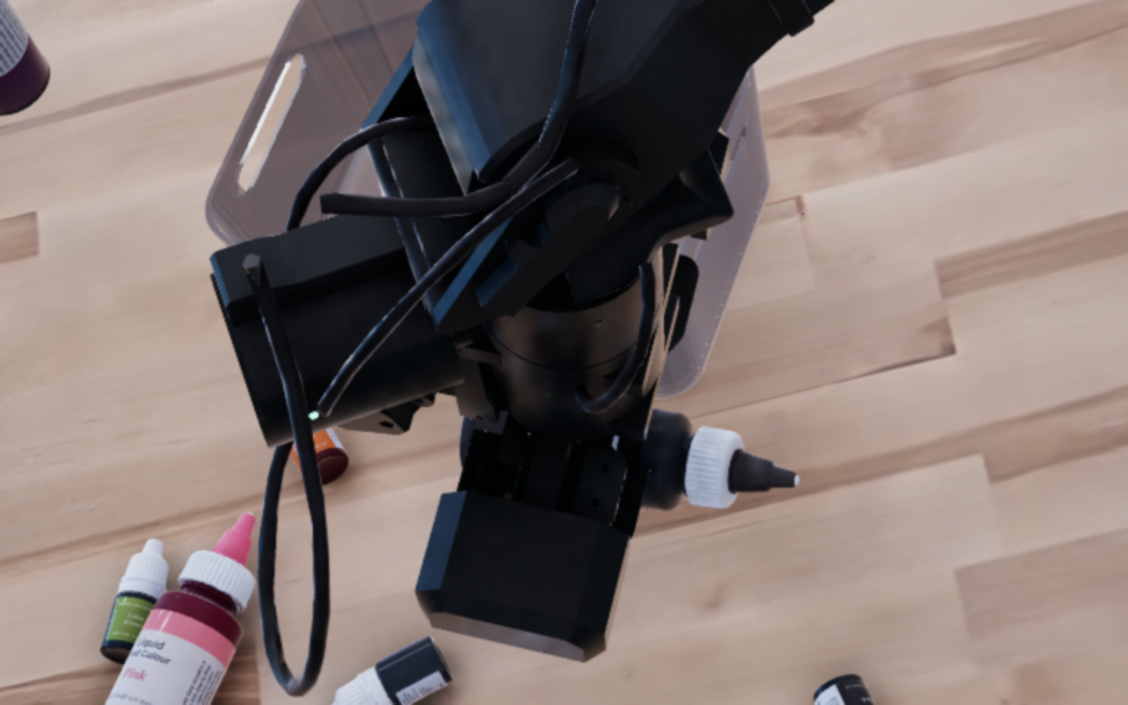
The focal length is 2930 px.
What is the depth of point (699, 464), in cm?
100.3
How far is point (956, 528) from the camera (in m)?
1.072
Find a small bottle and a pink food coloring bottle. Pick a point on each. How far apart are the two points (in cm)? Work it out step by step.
Small bottle: pixel (425, 671), depth ≈ 107.6 cm
Pink food coloring bottle: pixel (187, 620), depth ≈ 109.3 cm
Offset across the image ≈ 9.1 cm
Depth offset = 109.3 − 107.6 = 1.7 cm
Total distance = √(offset across the image² + depth offset²) = √(9.1² + 1.7²) = 9.3 cm
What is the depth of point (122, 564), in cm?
115.4
